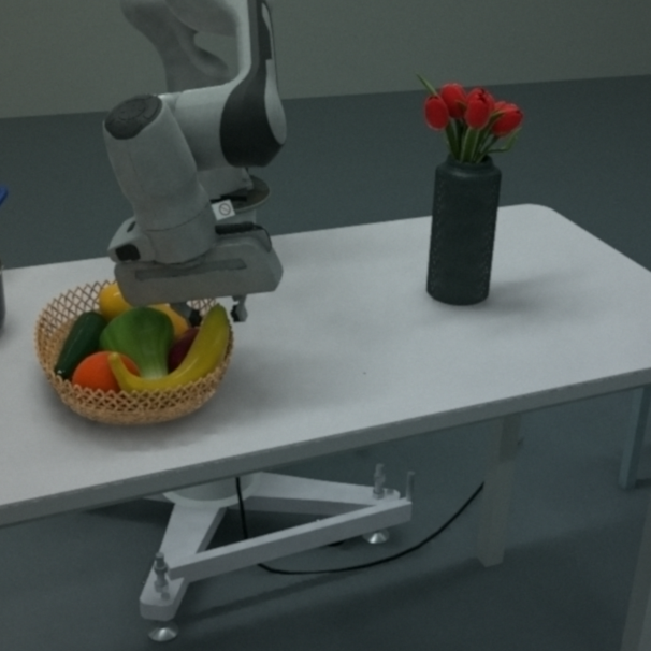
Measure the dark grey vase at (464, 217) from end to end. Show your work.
Physical size ≈ 21.1 cm
Endpoints: (457, 305), (469, 163)
Size in the image = √((469 − 457)² + (305 − 163)²) = 143 px
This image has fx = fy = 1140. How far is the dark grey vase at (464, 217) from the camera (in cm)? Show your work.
Depth = focal length × physical size ÷ size in the image = 1140 × 21.1 ÷ 143 = 168.2 cm
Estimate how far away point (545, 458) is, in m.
2.69
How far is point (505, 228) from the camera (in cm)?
195.1
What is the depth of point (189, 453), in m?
1.27
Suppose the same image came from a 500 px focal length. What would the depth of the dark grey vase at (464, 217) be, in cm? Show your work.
Depth = focal length × physical size ÷ size in the image = 500 × 21.1 ÷ 143 = 73.8 cm
